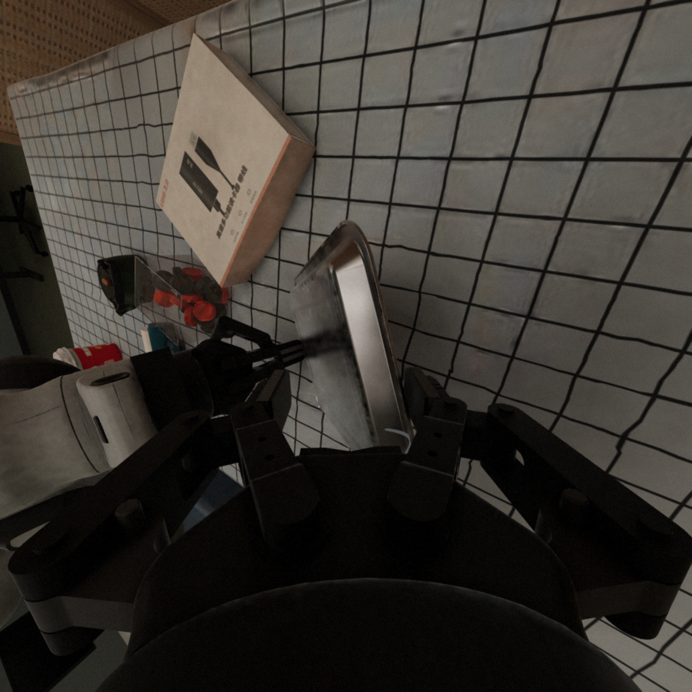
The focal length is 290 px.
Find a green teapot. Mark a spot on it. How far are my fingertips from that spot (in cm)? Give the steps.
Where the fingertips would meet: pixel (347, 386), depth ≈ 15.5 cm
Green teapot: pixel (124, 271), depth ≈ 50.5 cm
Ahead = object depth − fingertip depth = 50.5 − 15.5 = 35.0 cm
Right of the fingertips ≈ -38.9 cm
Down from the fingertips ≈ -15.2 cm
Distance = √(ahead² + right² + down²) = √(35.0² + (-38.9)² + (-15.2)²) = 54.5 cm
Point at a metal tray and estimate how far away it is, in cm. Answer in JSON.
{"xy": [363, 395], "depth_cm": 15.6}
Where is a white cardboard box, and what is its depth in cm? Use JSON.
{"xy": [240, 200], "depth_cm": 31.1}
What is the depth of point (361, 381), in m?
0.154
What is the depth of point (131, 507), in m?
0.067
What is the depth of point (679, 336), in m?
0.199
